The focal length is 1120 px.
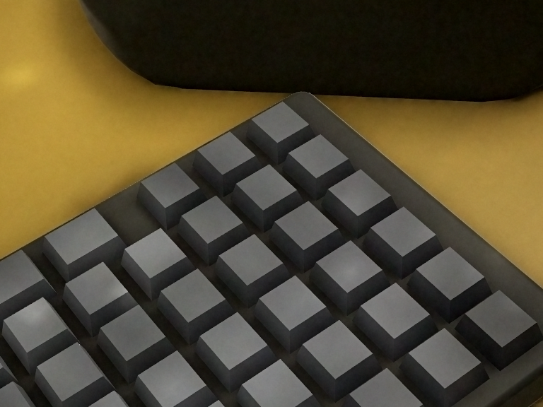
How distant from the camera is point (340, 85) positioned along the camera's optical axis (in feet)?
1.236

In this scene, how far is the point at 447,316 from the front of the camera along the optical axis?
29.4 centimetres

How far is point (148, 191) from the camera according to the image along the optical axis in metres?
0.327

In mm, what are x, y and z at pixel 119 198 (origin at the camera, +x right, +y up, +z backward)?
(-45, 2, -335)

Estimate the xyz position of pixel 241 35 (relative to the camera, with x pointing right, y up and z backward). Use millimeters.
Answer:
(-10, 55, -367)

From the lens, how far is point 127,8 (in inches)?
14.51

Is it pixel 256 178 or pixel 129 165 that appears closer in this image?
pixel 256 178

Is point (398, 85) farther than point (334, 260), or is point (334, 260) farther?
point (398, 85)

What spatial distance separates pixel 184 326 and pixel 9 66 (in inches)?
6.07

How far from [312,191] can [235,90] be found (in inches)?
2.83

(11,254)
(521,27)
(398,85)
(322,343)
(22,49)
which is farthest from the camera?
(22,49)

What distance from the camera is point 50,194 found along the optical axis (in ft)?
1.184

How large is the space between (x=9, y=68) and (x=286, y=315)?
0.553ft

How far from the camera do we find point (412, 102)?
14.77 inches

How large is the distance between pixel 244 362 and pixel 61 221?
97 mm

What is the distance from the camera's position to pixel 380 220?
1.046 feet

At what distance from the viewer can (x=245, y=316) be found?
0.302m

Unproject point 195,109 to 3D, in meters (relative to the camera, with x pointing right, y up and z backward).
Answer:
(-0.026, 0.032, -0.382)

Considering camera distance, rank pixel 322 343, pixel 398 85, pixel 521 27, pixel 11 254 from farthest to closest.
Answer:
pixel 398 85, pixel 521 27, pixel 11 254, pixel 322 343

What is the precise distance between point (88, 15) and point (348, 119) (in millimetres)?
101

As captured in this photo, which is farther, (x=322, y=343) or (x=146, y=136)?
(x=146, y=136)

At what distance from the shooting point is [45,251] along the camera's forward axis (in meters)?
0.322

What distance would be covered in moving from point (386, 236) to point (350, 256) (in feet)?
0.039
